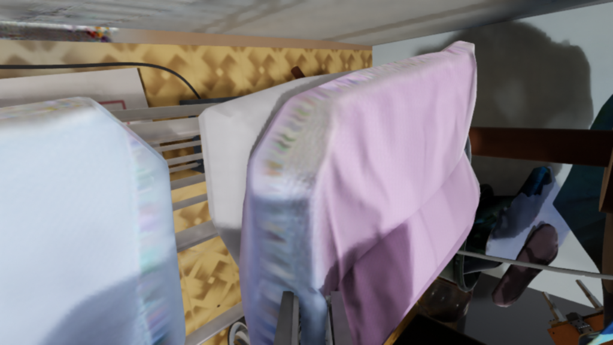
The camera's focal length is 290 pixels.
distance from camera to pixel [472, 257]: 0.98m.
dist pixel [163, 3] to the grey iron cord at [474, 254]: 0.64m.
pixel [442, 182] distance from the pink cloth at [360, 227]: 0.09m.
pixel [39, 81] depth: 0.57m.
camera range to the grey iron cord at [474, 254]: 0.40m.
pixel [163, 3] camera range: 0.52m.
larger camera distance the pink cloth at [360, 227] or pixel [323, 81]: Pixel [323, 81].
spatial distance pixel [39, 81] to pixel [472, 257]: 1.24m.
